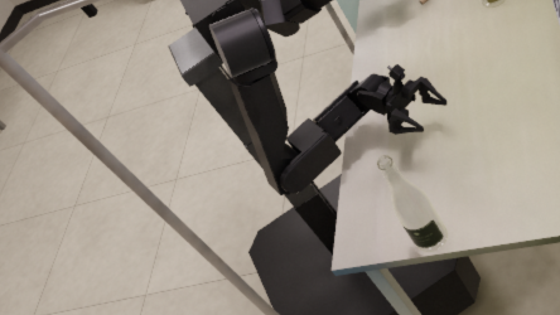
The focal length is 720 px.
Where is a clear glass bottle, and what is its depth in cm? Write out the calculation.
Pixel: (433, 229)
Edges: (394, 211), (424, 193)
Apparent size = √((424 − 394)² + (211 − 193)²) = 35 px
True size ≈ 7.2 cm
Distance from the camera = focal length × true size / apparent size = 720 × 7.2 / 35 = 148.1 cm
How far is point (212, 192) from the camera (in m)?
3.15
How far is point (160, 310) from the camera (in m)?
2.83
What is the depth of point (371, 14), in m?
2.23
